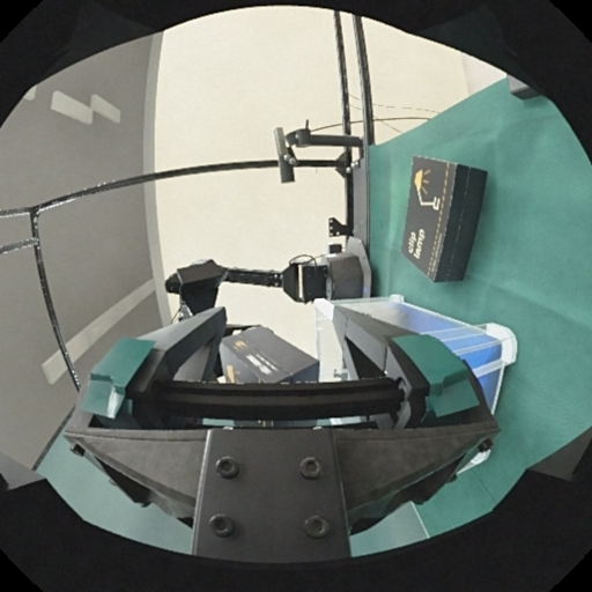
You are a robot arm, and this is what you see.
From where the picture was taken, the black box at (430, 234) is about 28.6 centimeters away.
The spot at pixel (360, 138) is at a depth of 53.8 centimeters.
The real-world distance between the black box at (430, 234) and the spot at pixel (213, 350) is approximately 27.3 centimeters.
